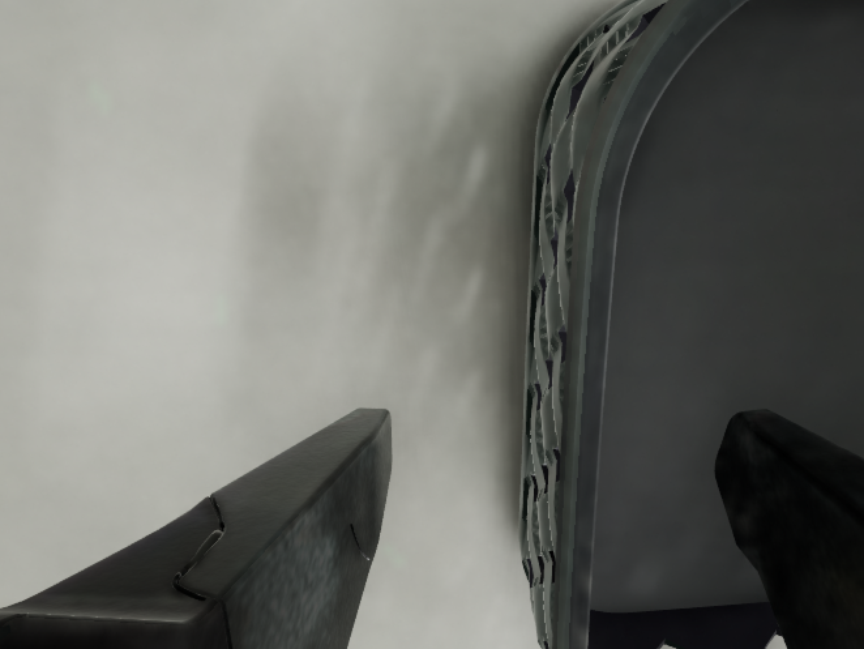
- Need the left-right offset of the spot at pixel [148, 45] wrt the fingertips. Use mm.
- Roughly 62 millimetres left.
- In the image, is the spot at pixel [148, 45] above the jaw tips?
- Yes.
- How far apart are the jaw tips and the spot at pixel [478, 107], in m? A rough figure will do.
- About 0.06 metres.
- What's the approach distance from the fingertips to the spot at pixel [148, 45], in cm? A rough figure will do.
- The spot at pixel [148, 45] is 2 centimetres ahead.
